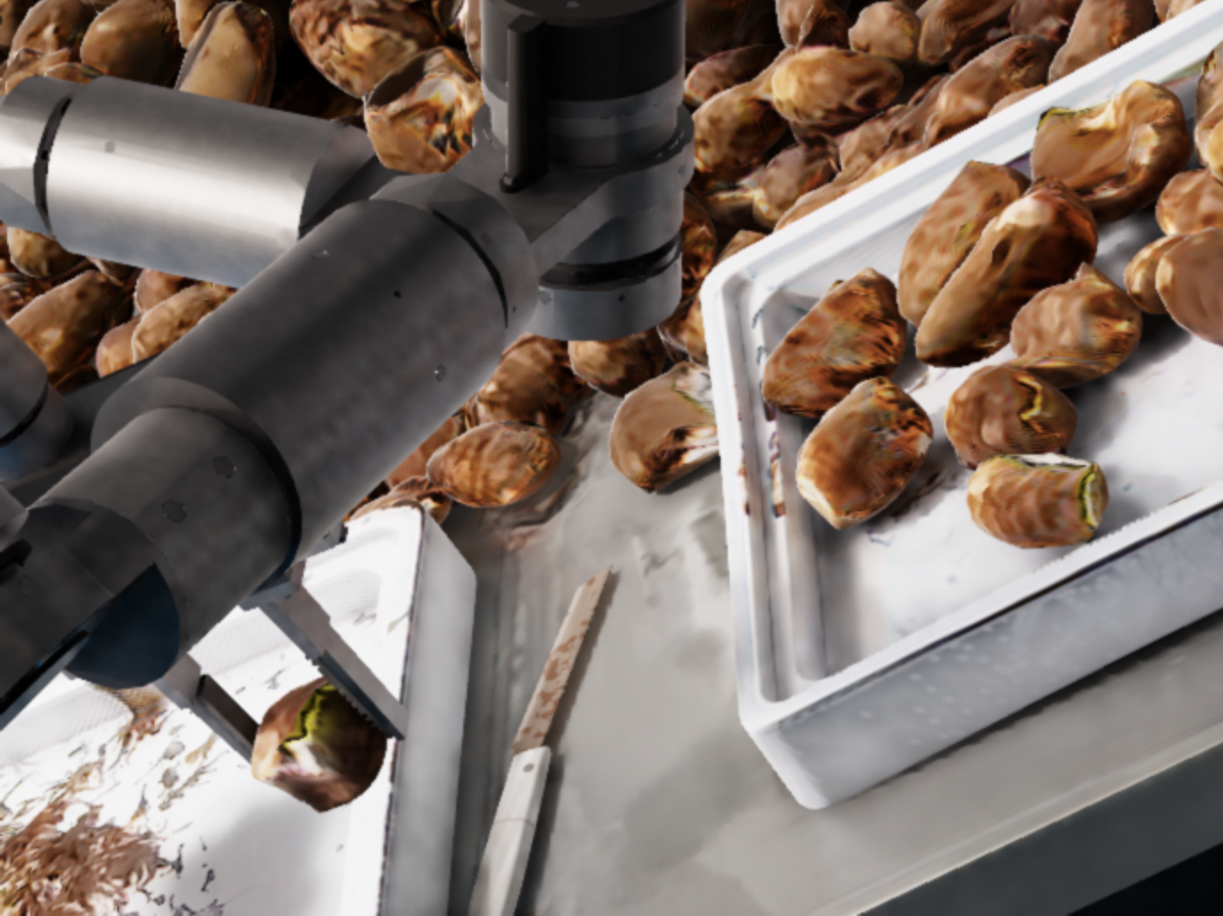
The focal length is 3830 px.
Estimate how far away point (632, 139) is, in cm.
117.2
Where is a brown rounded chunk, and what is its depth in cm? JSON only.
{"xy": [332, 760], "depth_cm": 143.1}
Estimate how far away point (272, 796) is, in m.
1.615
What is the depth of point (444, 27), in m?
1.801
